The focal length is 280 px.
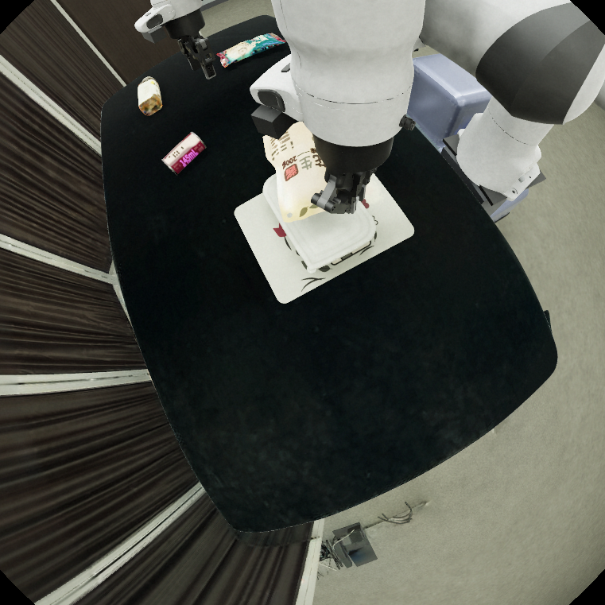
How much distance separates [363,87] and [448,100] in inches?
22.56

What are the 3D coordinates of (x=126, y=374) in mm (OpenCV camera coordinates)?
(-708, 292, 942)

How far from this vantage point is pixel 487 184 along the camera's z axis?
415 mm

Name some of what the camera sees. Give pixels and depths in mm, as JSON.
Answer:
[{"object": "drink can", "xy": [186, 149], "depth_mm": 481}, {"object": "snack bag", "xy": [230, 53], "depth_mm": 553}, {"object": "drink bottle", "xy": [153, 91], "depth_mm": 535}]

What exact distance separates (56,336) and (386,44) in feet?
3.625

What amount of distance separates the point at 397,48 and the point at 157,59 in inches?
67.94

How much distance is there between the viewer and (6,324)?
495 millimetres

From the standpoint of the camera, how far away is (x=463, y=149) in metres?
0.417

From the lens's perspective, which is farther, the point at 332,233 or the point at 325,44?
the point at 332,233

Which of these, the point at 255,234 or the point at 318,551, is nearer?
the point at 255,234

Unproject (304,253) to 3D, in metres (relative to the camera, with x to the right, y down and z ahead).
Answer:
(0.002, -0.073, 0.408)

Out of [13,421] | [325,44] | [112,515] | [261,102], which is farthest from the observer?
[112,515]

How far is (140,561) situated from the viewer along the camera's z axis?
0.398 meters

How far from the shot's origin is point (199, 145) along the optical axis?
0.492m

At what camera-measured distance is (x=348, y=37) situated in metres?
0.091

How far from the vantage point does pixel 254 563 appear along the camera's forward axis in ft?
1.707

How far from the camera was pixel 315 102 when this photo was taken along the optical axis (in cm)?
15.1

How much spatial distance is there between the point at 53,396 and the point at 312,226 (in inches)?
33.96
